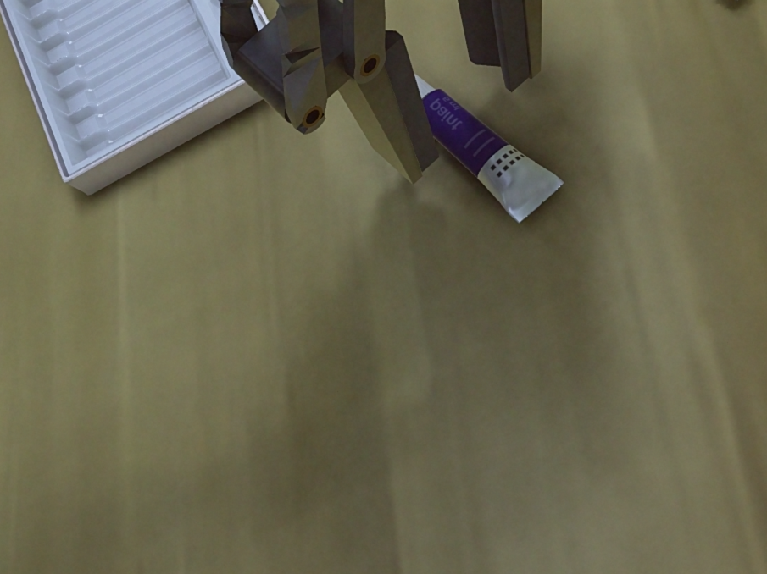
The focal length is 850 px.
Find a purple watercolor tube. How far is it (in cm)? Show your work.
Pixel: (533, 182)
Endpoints: (430, 92), (541, 203)
Size in the image = sqrt((541 - 430)^2 + (203 - 92)^2) = 157 px
Actual size: about 5.2 cm
Distance from the camera = focal length * actual size / size in the image = 850 * 5.2 / 157 = 28.2 cm
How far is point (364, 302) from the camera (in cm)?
28.1
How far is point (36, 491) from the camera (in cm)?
29.3
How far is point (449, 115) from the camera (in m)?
0.279
